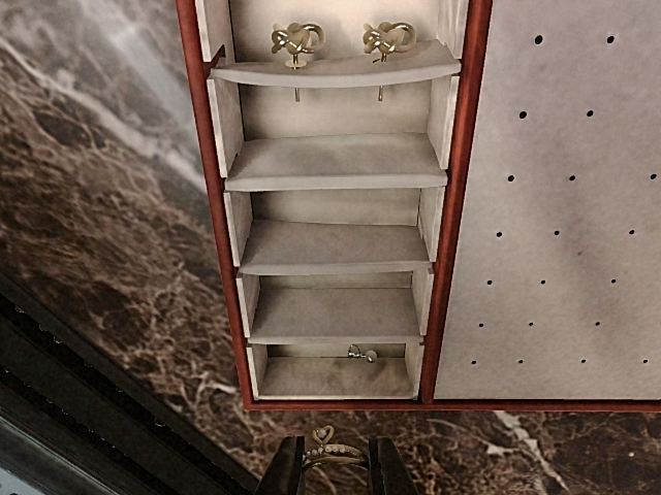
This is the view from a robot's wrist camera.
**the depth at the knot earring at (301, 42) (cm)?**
8.0 cm

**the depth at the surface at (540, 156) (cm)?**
8.6 cm

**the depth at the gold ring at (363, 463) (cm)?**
8.3 cm

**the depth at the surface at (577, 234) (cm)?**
9.5 cm

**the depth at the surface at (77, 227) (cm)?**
12.2 cm

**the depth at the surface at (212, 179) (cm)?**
8.9 cm

